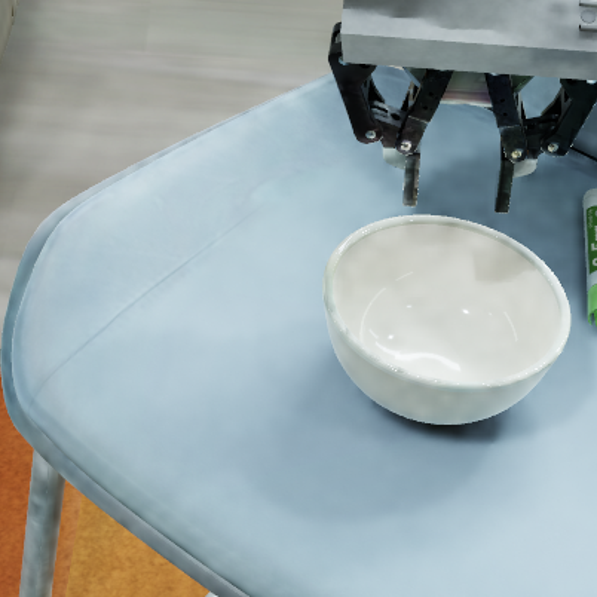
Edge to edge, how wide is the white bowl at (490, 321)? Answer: 0.128 m
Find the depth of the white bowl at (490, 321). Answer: 0.793 m
